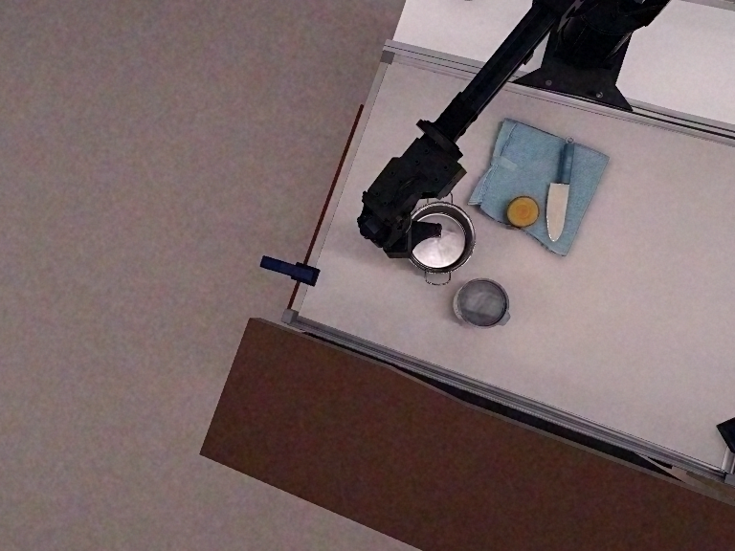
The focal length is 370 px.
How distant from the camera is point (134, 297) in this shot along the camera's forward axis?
4.536 feet

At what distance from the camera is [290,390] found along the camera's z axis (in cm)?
43.8

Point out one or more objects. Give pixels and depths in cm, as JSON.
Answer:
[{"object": "blue handled utensil", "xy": [560, 206], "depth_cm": 52.6}, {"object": "light blue folded cloth", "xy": [508, 173], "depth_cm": 54.3}]

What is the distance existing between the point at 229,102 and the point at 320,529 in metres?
1.559

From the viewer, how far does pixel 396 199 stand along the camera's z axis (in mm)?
331

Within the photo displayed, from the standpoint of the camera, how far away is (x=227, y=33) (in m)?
1.467

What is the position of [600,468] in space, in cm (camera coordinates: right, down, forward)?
(24.7, 20.4, 39.5)

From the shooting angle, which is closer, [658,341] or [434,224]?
[434,224]

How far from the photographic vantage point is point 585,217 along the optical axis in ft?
1.764

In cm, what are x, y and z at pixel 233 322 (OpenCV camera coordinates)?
(-47.7, 16.9, 133.3)

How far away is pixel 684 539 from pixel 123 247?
5.440 ft

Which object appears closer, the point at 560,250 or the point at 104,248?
the point at 560,250

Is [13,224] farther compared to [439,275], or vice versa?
[13,224]

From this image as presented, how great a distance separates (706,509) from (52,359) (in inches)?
71.87

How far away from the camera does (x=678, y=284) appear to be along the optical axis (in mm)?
515

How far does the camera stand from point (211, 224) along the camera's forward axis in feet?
4.542

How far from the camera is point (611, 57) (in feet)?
1.780

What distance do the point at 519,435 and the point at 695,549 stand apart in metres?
0.198
